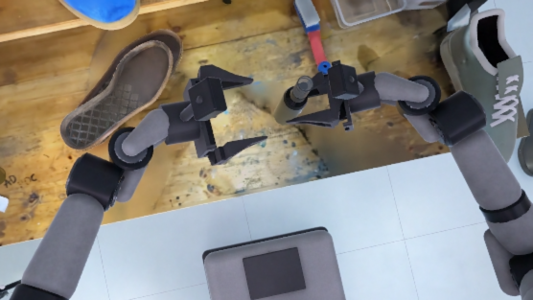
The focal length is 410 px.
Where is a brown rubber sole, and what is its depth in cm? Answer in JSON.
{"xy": [108, 111], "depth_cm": 76.4}
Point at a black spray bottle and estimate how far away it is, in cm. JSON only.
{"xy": [291, 104], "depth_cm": 61.1}
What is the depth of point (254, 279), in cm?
145.0
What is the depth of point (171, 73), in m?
0.784
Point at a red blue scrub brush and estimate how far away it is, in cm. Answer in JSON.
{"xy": [308, 19], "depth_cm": 77.9}
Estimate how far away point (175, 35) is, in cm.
77.8
